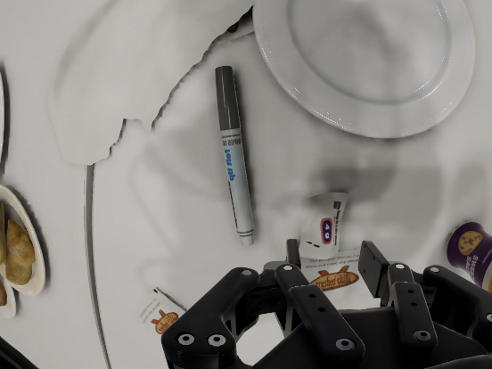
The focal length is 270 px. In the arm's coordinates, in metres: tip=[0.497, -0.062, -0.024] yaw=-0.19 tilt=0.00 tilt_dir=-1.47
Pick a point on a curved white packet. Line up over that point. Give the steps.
Curved white packet: pixel (316, 245)
Going straight down, the gripper lands at: (321, 236)
Gap right in the image ~ -0.003 m
Gap up in the image ~ -0.009 m
Image right, in the arm's axes = (cos(yaw), sin(yaw)) = (cos(-0.19), sin(-0.19)) = (0.982, -0.189)
Image up, in the arm's axes = (-sin(yaw), cos(yaw)) = (0.189, 0.982)
Move = gap right * image right + gap up * image up = -0.003 * (0.982, -0.189) + (-0.009) * (0.189, 0.982) = (-0.005, -0.008) m
New position = tip + move = (0.497, -0.062) + (-0.005, -0.008) = (0.492, -0.070) m
Length of the move = sqrt((-0.005)**2 + (-0.008)**2) = 0.009 m
Already lined up (within 0.02 m)? 0.009 < 0.02, so yes
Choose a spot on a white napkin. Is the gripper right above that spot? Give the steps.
White napkin: pixel (179, 21)
Going straight down, the gripper lands at: (321, 236)
Gap right in the image ~ -0.119 m
Gap up in the image ~ 0.162 m
Image right, in the arm's axes = (cos(yaw), sin(yaw)) = (cos(-0.19), sin(-0.19)) = (0.982, -0.189)
Image up, in the arm's axes = (-sin(yaw), cos(yaw)) = (0.189, 0.982)
Move = gap right * image right + gap up * image up = -0.119 * (0.982, -0.189) + 0.162 * (0.189, 0.982) = (-0.086, 0.182) m
New position = tip + move = (0.497, -0.062) + (-0.086, 0.182) = (0.411, 0.120) m
Length of the move = sqrt((-0.086)**2 + 0.182**2) = 0.201 m
Lined up (within 0.02 m)? 0.201 >= 0.02, so no
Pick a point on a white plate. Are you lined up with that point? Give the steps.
White plate: pixel (346, 18)
Going straight down, the gripper lands at: (321, 236)
Gap right in the image ~ 0.010 m
Gap up in the image ~ 0.168 m
Image right, in the arm's axes = (cos(yaw), sin(yaw)) = (cos(-0.19), sin(-0.19)) = (0.982, -0.189)
Image up, in the arm's axes = (-sin(yaw), cos(yaw)) = (0.189, 0.982)
Move = gap right * image right + gap up * image up = 0.010 * (0.982, -0.189) + 0.168 * (0.189, 0.982) = (0.042, 0.163) m
New position = tip + move = (0.497, -0.062) + (0.042, 0.163) = (0.539, 0.101) m
Length of the move = sqrt(0.042**2 + 0.163**2) = 0.168 m
Lined up (within 0.02 m)? 0.168 >= 0.02, so no
